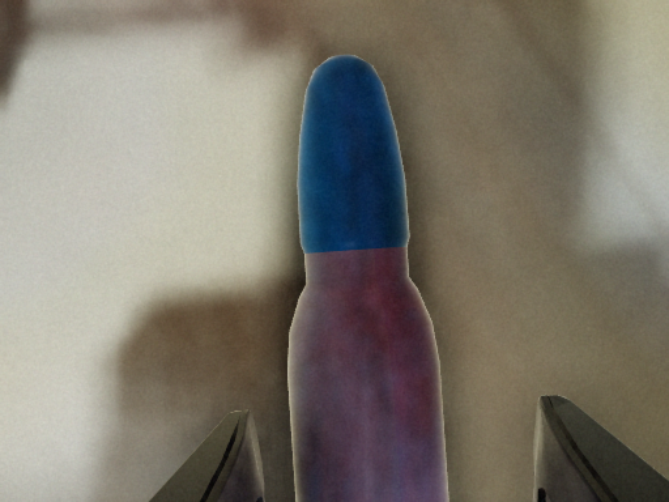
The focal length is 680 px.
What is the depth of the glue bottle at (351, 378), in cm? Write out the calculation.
True size ≈ 2.2 cm
Edges: (288, 383), (440, 373)
Size in pixels = √((440 - 288)² + (383 - 373)²) = 152 px
Distance = focal length × true size / size in pixels = 680 × 2.2 / 152 = 9.8 cm
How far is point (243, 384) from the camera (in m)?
0.11
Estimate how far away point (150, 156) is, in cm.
11.2
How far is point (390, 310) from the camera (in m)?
0.10
